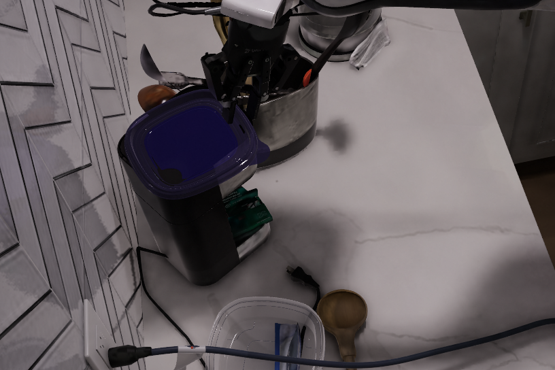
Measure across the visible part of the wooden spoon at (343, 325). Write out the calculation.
Actual span ≈ 6.2 cm
Edge pixels: (330, 332), (367, 314)
Apparent span = √((367 − 330)² + (332 − 314)²) = 41 px
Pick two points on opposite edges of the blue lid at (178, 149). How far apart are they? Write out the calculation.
Actual span ≈ 17.2 cm
Edge pixels: (134, 172), (245, 115)
Apparent span = √((245 − 134)² + (172 − 115)²) = 125 px
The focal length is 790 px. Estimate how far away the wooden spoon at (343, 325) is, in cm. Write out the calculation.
Distance = focal length × actual span ÷ apparent span = 790 × 6.2 ÷ 41 = 119.5 cm
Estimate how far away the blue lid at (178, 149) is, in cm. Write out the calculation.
Distance = focal length × actual span ÷ apparent span = 790 × 17.2 ÷ 125 = 108.7 cm
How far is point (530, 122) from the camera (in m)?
2.121
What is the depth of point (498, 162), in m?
1.309
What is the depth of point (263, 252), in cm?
129.1
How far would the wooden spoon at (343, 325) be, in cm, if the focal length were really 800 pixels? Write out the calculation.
Distance = focal length × actual span ÷ apparent span = 800 × 6.2 ÷ 41 = 121.0 cm
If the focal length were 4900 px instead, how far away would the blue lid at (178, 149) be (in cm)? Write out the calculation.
Distance = focal length × actual span ÷ apparent span = 4900 × 17.2 ÷ 125 = 674.2 cm
